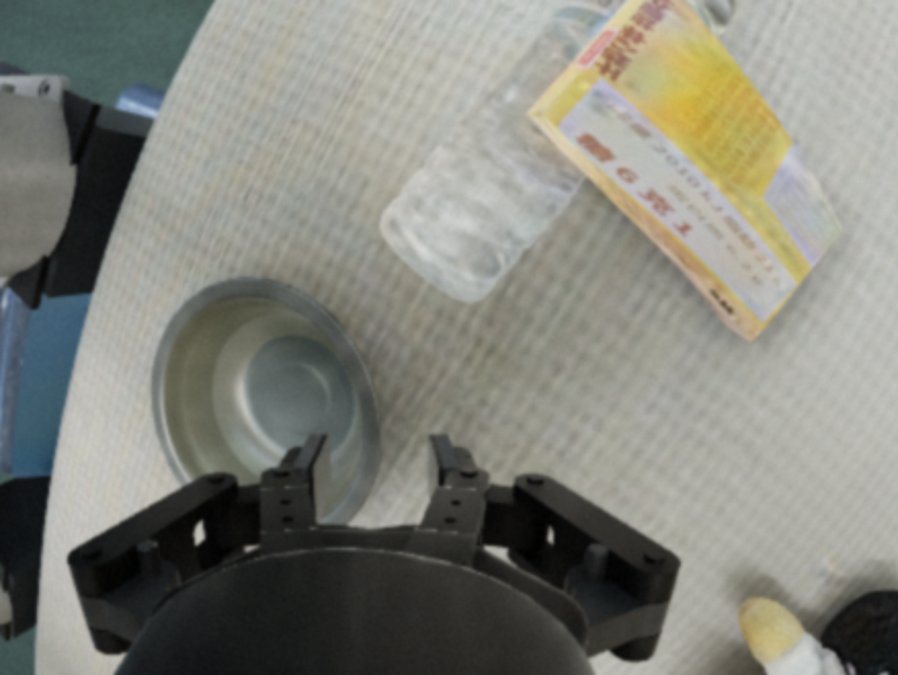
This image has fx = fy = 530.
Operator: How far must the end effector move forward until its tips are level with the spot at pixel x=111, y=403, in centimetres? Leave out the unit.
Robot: 16.0
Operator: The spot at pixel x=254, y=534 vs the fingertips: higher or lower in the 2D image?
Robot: lower
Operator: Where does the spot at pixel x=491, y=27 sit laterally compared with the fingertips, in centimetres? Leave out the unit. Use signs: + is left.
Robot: -5.3
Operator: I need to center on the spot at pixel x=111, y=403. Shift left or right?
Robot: left
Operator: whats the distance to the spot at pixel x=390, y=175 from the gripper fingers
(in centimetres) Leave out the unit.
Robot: 14.7
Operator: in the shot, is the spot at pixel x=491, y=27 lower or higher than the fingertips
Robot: higher
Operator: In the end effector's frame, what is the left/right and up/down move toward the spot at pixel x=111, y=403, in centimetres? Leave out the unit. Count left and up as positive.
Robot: 19.9, -2.0
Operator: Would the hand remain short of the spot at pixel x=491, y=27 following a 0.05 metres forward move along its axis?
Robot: yep
